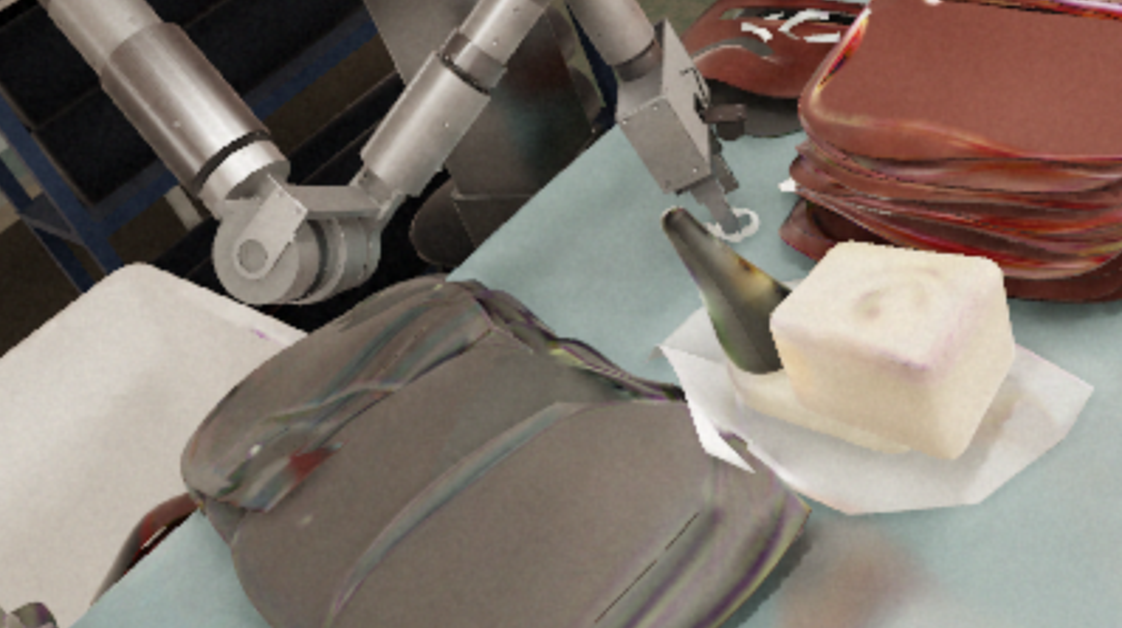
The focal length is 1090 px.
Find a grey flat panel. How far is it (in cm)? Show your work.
Pixel: (404, 525)
Edges: (347, 579), (560, 403)
Apparent span = √((560 − 347)² + (579 − 403)²) = 276 px
True span ≈ 22.0 cm
Distance from the camera = focal length × true span / apparent span = 1090 × 22.0 / 276 = 86.9 cm
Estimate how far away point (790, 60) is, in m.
1.20
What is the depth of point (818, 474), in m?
0.76
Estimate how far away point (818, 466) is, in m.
0.76
